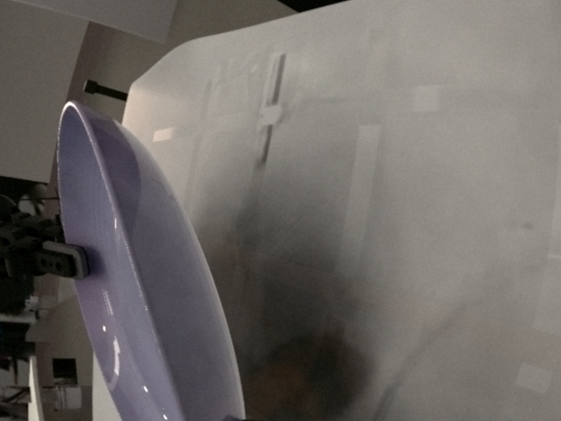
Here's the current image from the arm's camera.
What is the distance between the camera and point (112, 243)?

I'd estimate 0.211 meters.

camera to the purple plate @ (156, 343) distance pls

Estimated at 0.071 meters.

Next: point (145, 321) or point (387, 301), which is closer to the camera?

Point (387, 301) is nearer the lens.

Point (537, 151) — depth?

I'd estimate 0.110 meters.

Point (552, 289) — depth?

Roughly 0.100 meters from the viewpoint.

